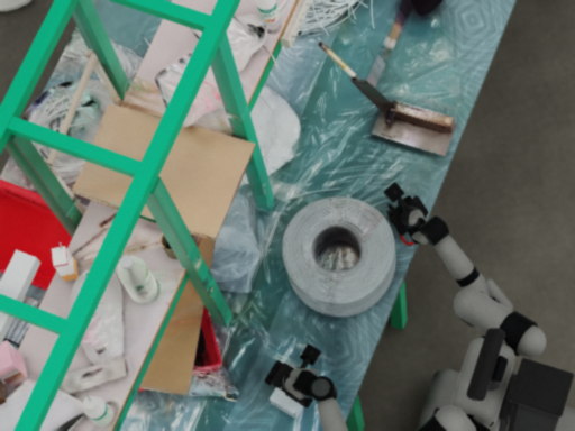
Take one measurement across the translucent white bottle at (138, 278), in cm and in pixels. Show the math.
Physical span ≈ 7.0 cm
Edges: (124, 287), (150, 272)
Span in the image = √((150 − 124)² + (287 − 272)²) = 30 px
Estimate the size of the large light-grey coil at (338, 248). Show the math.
Physical span ≈ 32.1 cm
Edges: (338, 196), (338, 309)
Span in the image = 309 − 196 = 113 px
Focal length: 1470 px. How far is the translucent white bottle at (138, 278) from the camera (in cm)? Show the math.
Depth = focal length × physical span / span in the image = 1470 × 7.0 / 30 = 343.0 cm
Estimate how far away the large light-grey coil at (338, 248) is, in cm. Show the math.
Depth = focal length × physical span / span in the image = 1470 × 32.1 / 113 = 417.6 cm
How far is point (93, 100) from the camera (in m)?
4.312
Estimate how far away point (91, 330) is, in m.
3.546
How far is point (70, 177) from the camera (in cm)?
422.5
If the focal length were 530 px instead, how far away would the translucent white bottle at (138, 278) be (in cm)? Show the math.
Depth = focal length × physical span / span in the image = 530 × 7.0 / 30 = 123.7 cm
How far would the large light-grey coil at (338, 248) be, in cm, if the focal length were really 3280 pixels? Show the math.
Depth = focal length × physical span / span in the image = 3280 × 32.1 / 113 = 931.8 cm
